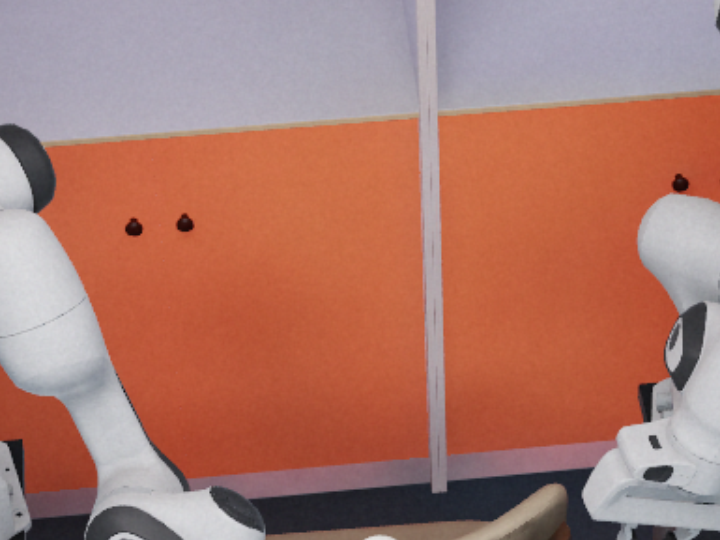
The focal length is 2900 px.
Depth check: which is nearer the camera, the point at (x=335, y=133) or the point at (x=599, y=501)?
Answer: the point at (x=599, y=501)
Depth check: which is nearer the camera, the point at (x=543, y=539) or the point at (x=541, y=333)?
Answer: the point at (x=543, y=539)
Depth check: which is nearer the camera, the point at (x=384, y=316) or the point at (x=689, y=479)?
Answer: the point at (x=689, y=479)
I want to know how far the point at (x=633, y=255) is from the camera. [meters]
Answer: 4.34m
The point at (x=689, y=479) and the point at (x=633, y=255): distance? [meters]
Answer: 1.32m
